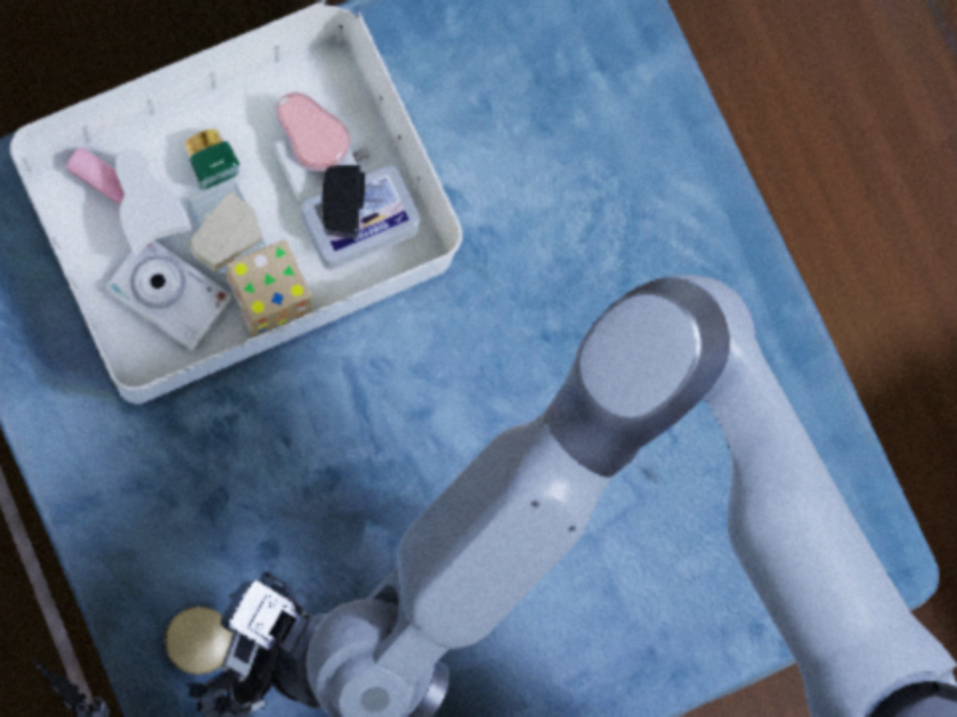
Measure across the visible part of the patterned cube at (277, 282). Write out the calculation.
Real size ≈ 6.1 cm
Opposite edges: (237, 301), (302, 272)
Size in pixels = √((302 − 237)² + (301 − 272)²) = 71 px
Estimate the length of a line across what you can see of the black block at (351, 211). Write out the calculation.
Real size ≈ 6.3 cm
Opposite edges: (351, 165), (351, 238)
Size in pixels = 238 − 165 = 73 px
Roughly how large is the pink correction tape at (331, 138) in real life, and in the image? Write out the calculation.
Real size ≈ 7.1 cm
Opposite edges: (297, 92), (331, 165)
Size in pixels = √((331 − 297)² + (165 − 92)²) = 81 px
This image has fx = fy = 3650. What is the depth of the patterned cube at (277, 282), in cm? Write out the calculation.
Depth = focal length × real size ÷ size in pixels = 3650 × 6.1 ÷ 71 = 313.6 cm
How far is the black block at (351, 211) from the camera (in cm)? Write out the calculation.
Depth = focal length × real size ÷ size in pixels = 3650 × 6.3 ÷ 73 = 315.0 cm
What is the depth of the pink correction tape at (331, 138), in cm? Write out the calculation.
Depth = focal length × real size ÷ size in pixels = 3650 × 7.1 ÷ 81 = 319.9 cm
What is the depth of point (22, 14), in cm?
391.0
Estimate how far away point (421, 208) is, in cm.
317.1
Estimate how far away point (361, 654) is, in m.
2.742
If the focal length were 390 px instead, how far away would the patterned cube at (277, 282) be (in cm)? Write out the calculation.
Depth = focal length × real size ÷ size in pixels = 390 × 6.1 ÷ 71 = 33.5 cm
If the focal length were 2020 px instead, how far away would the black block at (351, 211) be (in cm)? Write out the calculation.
Depth = focal length × real size ÷ size in pixels = 2020 × 6.3 ÷ 73 = 174.3 cm
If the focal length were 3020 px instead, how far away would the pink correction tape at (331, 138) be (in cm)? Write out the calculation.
Depth = focal length × real size ÷ size in pixels = 3020 × 7.1 ÷ 81 = 264.7 cm
